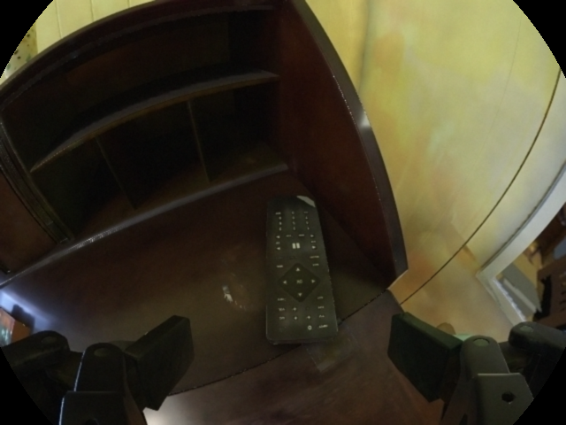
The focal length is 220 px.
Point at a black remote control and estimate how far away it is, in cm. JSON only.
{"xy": [286, 311], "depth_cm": 15.7}
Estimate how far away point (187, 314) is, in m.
0.18
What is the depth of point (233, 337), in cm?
16.4
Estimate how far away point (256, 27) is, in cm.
23.7
